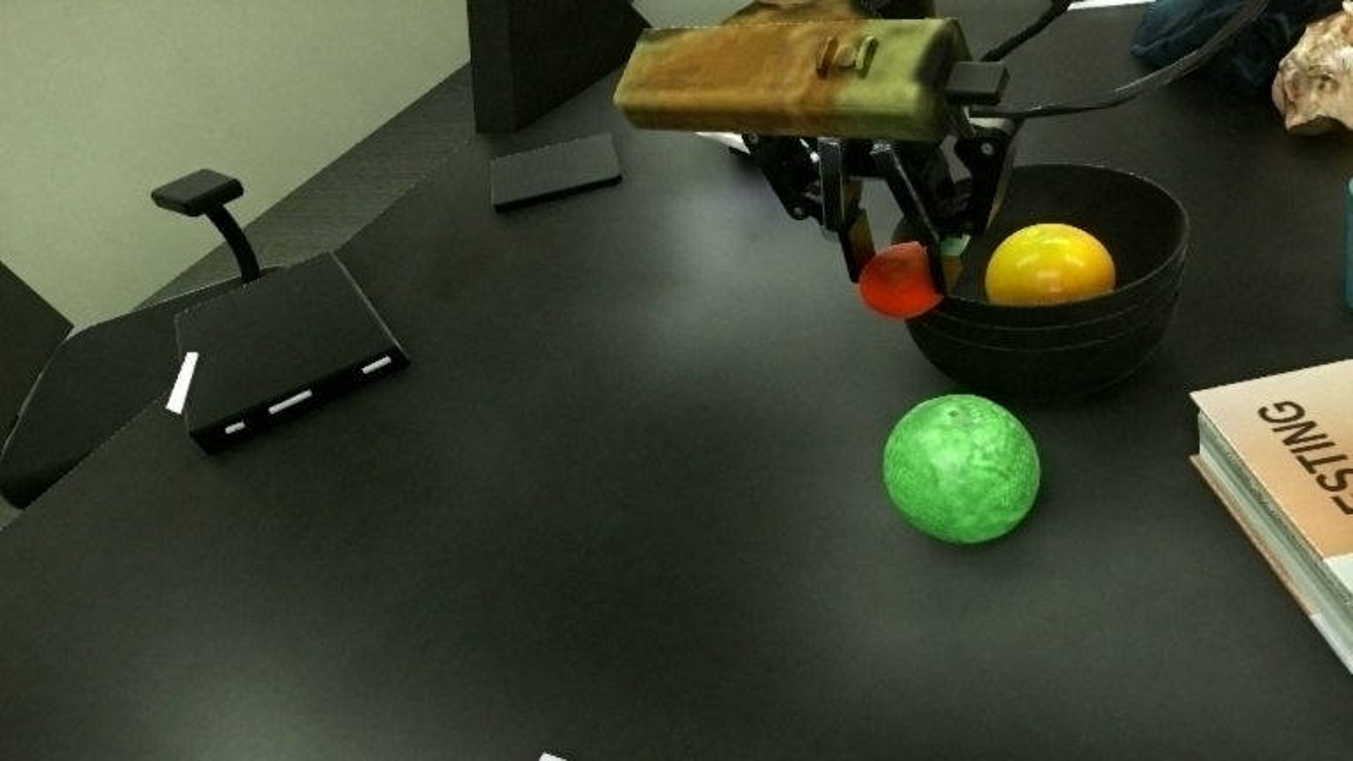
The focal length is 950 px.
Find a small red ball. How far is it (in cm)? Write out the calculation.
Position in the image: (888, 293)
Opposite edges: (885, 248), (909, 316)
Size in pixels = sqrt((909 - 885)**2 + (316 - 248)**2) = 72 px
Real size ~ 3.9 cm
Depth = focal length * real size / size in pixels = 950 * 3.9 / 72 = 51.5 cm
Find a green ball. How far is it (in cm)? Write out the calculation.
Position in the image: (982, 448)
Opposite edges: (887, 487), (1035, 450)
Size in pixels = sqrt((1035 - 887)**2 + (487 - 450)**2) = 153 px
Real size ~ 7.9 cm
Depth = focal length * real size / size in pixels = 950 * 7.9 / 153 = 49.1 cm
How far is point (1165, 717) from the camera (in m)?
0.422
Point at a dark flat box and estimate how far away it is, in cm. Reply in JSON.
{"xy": [300, 342], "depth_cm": 84.4}
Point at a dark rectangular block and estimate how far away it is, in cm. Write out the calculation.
Position in the image: (536, 185)
Opposite edges: (491, 188), (617, 156)
Size in pixels = sqrt((617 - 491)**2 + (188 - 156)**2) = 130 px
Real size ~ 14.3 cm
Depth = focal length * real size / size in pixels = 950 * 14.3 / 130 = 104.5 cm
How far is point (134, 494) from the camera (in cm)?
75.4
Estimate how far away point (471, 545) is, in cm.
61.6
